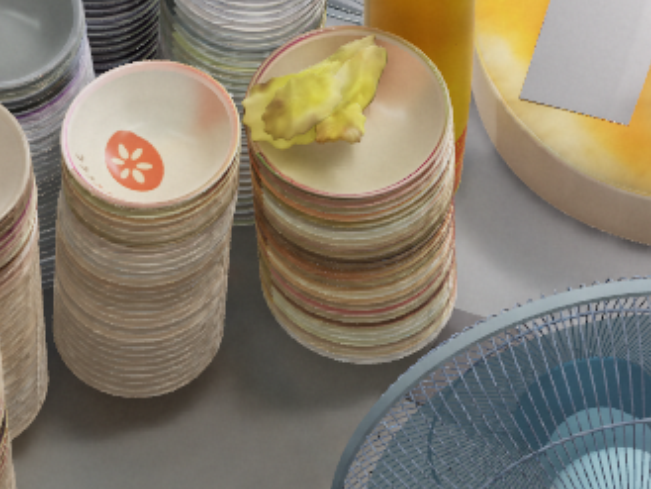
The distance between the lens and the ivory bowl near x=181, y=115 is 4.48 meters.
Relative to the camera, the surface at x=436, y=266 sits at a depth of 4.57 meters.
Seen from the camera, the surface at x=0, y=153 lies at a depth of 4.39 meters.
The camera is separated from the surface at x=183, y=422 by 4.65 meters.
